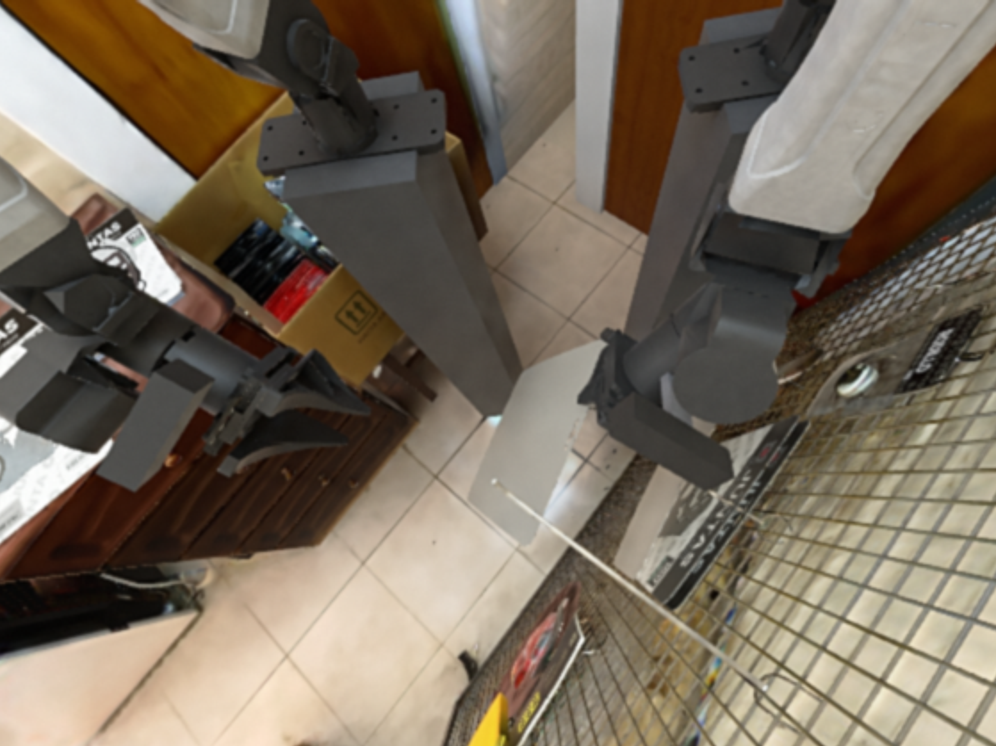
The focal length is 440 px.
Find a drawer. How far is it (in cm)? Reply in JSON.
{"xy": [344, 479], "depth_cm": 124.9}
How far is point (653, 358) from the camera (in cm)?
34.9
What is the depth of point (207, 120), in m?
0.833
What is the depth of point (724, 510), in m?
0.467
